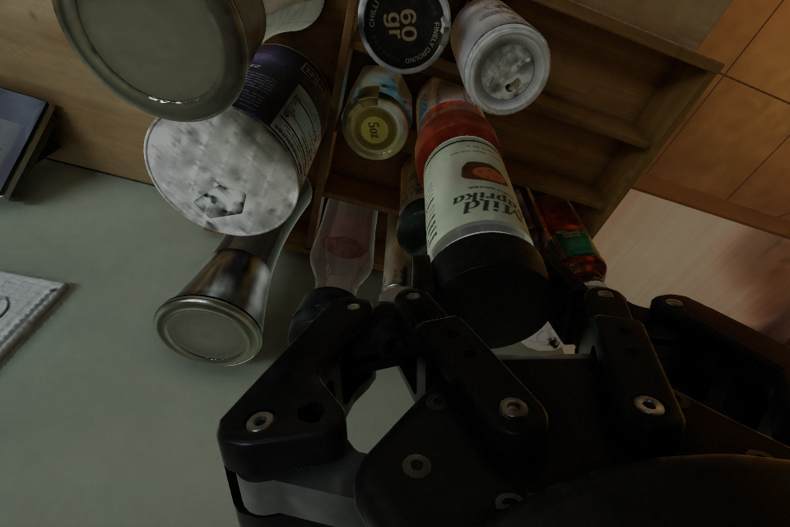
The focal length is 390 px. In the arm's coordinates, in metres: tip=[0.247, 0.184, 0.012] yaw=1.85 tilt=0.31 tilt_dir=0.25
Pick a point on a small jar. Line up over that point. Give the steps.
Small jar: pixel (388, 119)
Going straight down, the gripper lands at: (476, 252)
Offset right in the image ≈ -0.046 m
Offset up in the image ≈ 0.014 m
Image right, in the arm's axes = (cos(yaw), sin(yaw)) = (cos(1.85), sin(1.85)) = (-0.276, 0.961)
Image up, in the arm's axes = (-sin(yaw), cos(yaw)) = (-0.961, -0.276)
Move = offset right × image right + offset up × image up = -0.046 × (-0.276, 0.961) + 0.014 × (-0.961, -0.276) = (-0.001, -0.048) m
Goal = tip + move = (0.247, 0.184) + (-0.001, -0.048) = (0.246, 0.136) m
Distance to move = √((-0.001)² + (-0.048)²) = 0.048 m
Lined up already (within 0.02 m)? 0.048 ≥ 0.02, so no
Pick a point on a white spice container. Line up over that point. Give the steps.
White spice container: pixel (481, 52)
Going straight down, the gripper lands at: (476, 252)
Offset right in the image ≈ 0.008 m
Offset up in the image ≈ 0.064 m
Image right, in the arm's axes = (cos(yaw), sin(yaw)) = (cos(1.85), sin(1.85)) = (-0.276, 0.961)
Image up, in the arm's axes = (-sin(yaw), cos(yaw)) = (-0.961, -0.276)
Move = offset right × image right + offset up × image up = 0.008 × (-0.276, 0.961) + 0.064 × (-0.961, -0.276) = (-0.064, -0.010) m
Goal = tip + move = (0.247, 0.184) + (-0.064, -0.010) = (0.183, 0.174) m
Distance to move = √((-0.064)² + (-0.010)²) = 0.065 m
Lined up already (within 0.02 m)? 0.065 ≥ 0.02, so no
